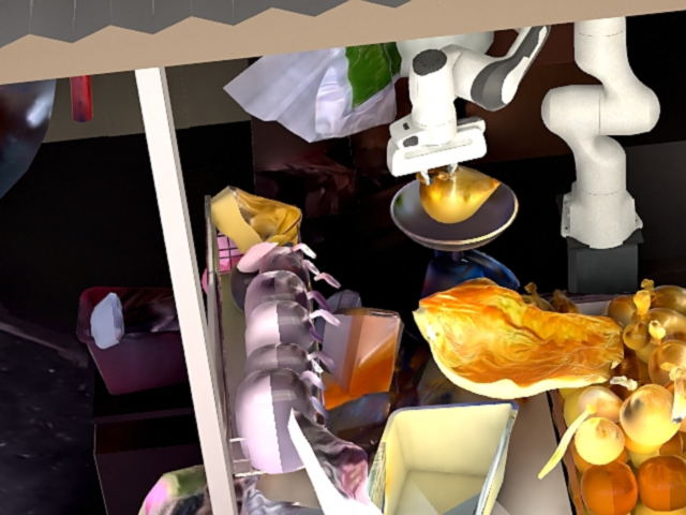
nearer the camera, pixel x=676, y=2 or pixel x=258, y=333 = pixel x=676, y=2
foreground pick, pixel x=502, y=438 vs pixel x=566, y=186 = pixel x=502, y=438
depth of pixel x=494, y=171 = 17.3 ft
lens-to-pixel x=508, y=132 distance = 16.9 ft
